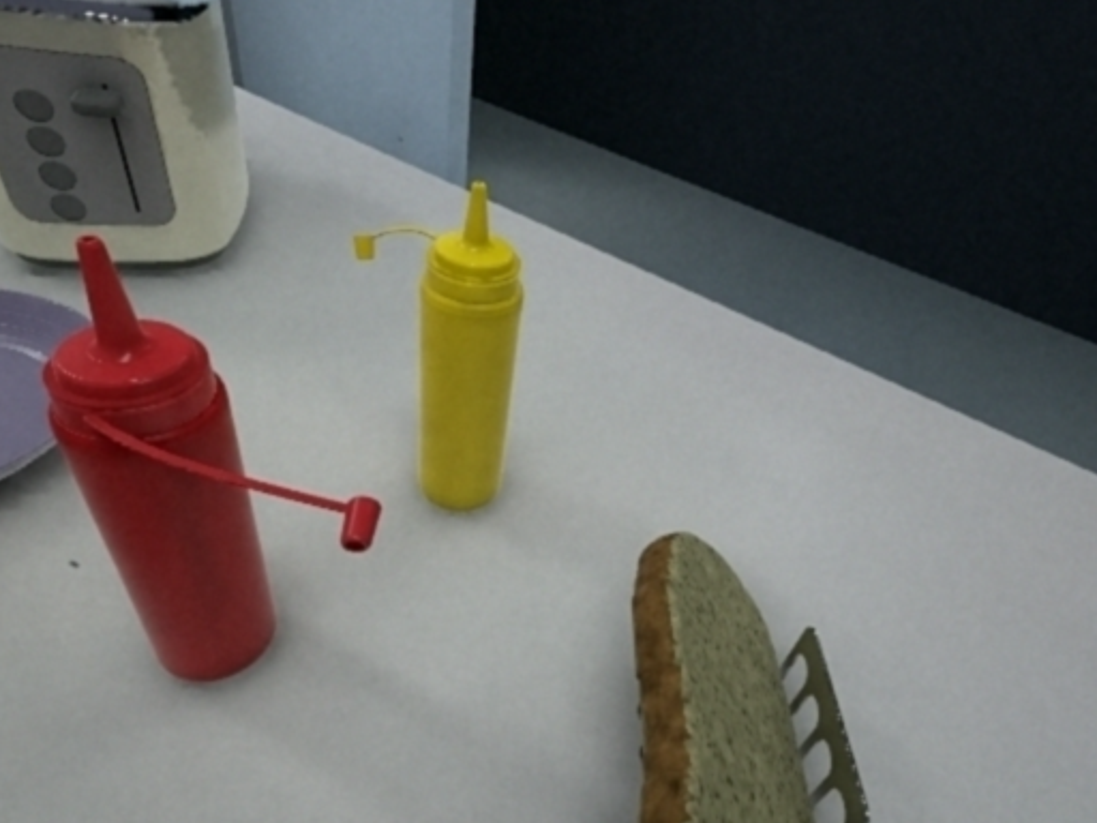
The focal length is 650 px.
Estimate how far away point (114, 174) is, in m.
0.431
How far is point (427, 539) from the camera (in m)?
0.351
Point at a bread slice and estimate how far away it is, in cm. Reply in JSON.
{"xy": [731, 682], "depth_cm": 25.4}
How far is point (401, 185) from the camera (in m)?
0.697
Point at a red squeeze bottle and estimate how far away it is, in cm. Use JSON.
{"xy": [217, 616], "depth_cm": 24.9}
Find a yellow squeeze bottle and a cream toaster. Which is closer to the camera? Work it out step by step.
Yellow squeeze bottle: at (451, 335), depth ≈ 29.4 cm
Cream toaster: at (127, 127), depth ≈ 41.7 cm
Depths: 29.4 < 41.7
Closer to the camera: yellow squeeze bottle
